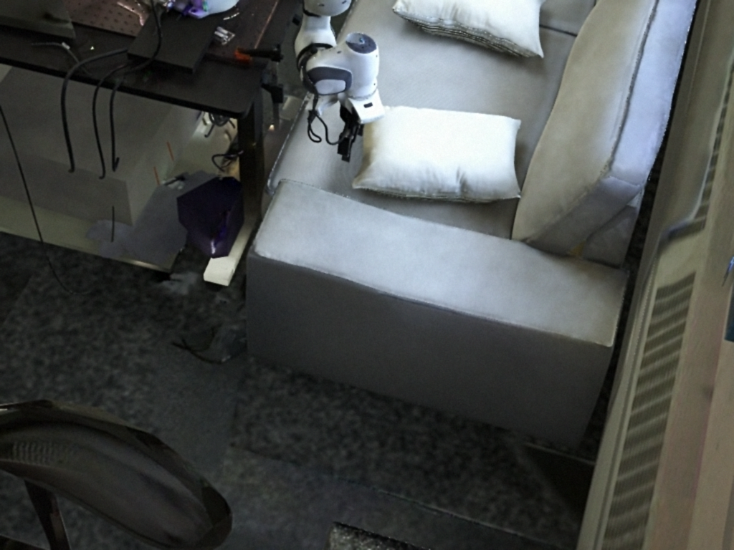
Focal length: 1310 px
From the viewpoint of this photo, the dark cable at (x=125, y=50) is 3.02 m away.
From the viewpoint of this photo, the couch back cushion at (x=566, y=166) is 3.01 m away.
From the viewpoint of this photo, pixel (x=585, y=230) is 2.97 m away.
